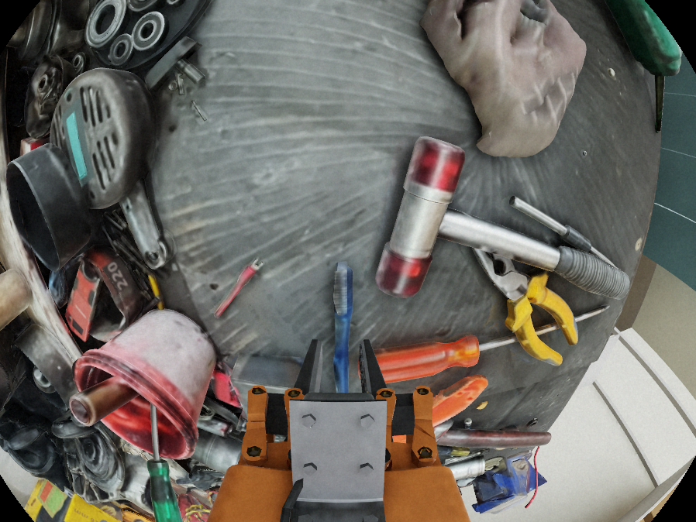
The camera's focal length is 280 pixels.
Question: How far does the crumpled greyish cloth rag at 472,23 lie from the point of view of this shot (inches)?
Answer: The crumpled greyish cloth rag at 472,23 is at a depth of 4.1 inches.

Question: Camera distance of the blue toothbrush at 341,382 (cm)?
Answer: The blue toothbrush at 341,382 sits 23.3 centimetres from the camera.

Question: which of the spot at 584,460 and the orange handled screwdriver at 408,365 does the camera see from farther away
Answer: Between the spot at 584,460 and the orange handled screwdriver at 408,365, the greater distance from the camera belongs to the spot at 584,460.

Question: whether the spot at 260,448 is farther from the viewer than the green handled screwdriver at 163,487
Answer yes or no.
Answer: No.

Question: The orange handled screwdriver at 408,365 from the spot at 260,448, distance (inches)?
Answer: The distance separating the orange handled screwdriver at 408,365 and the spot at 260,448 is roughly 5.8 inches.

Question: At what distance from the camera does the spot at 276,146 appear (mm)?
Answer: The camera sees the spot at 276,146 at a depth of 159 millimetres.

